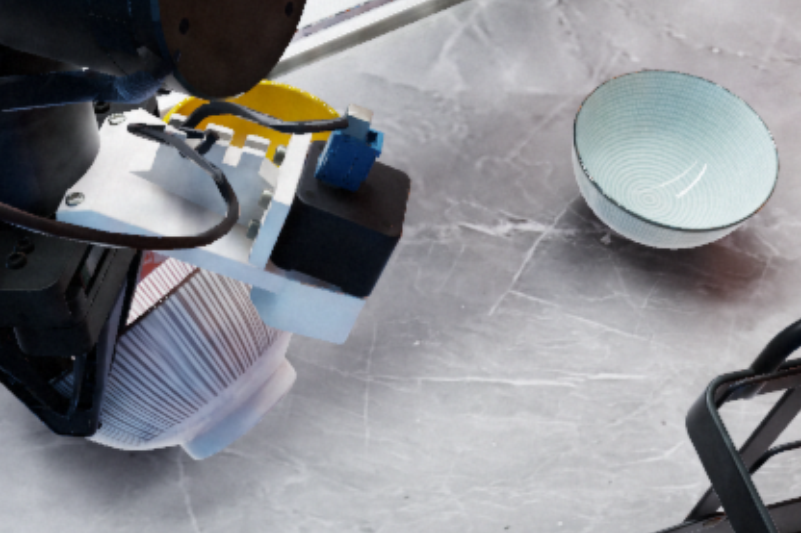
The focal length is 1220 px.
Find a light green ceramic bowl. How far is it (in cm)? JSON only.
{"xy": [692, 137], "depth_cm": 71.7}
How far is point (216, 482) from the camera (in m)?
0.612
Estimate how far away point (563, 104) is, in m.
0.762
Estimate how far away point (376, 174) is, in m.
0.342
